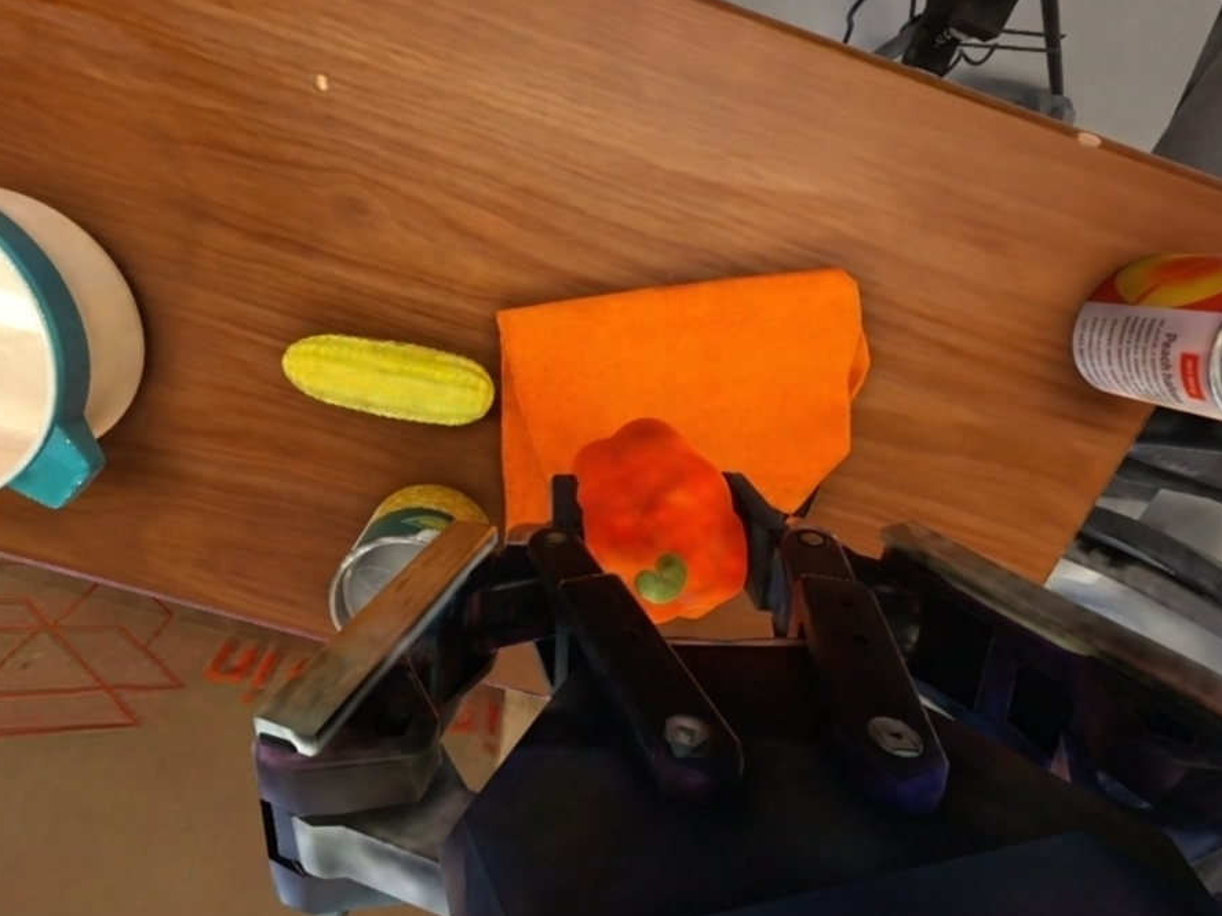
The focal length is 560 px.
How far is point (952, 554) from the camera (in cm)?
11.0
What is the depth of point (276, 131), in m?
0.239
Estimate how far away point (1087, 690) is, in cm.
8.3
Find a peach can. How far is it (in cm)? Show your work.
Position in the image: (1122, 350)
Endpoints: (1163, 406), (1201, 255)
Size in the image = sqrt((1201 - 1163)**2 + (406 - 255)**2) = 156 px
Real size ~ 6.1 cm
Depth = focal length * real size / size in the image = 560 * 6.1 / 156 = 21.9 cm
